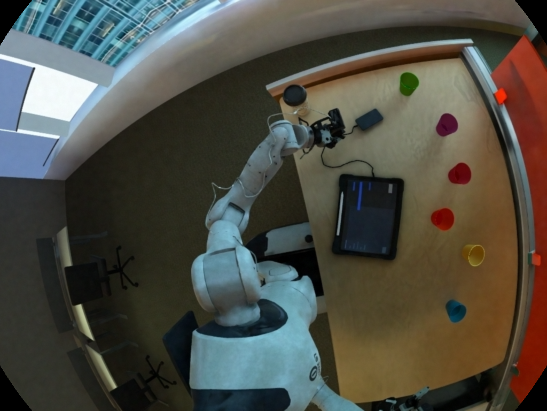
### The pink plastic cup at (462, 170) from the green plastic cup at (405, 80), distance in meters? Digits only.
0.426

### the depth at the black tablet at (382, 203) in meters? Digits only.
0.744

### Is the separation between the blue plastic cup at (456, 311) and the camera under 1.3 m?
Yes.

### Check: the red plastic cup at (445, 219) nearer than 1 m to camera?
Yes.

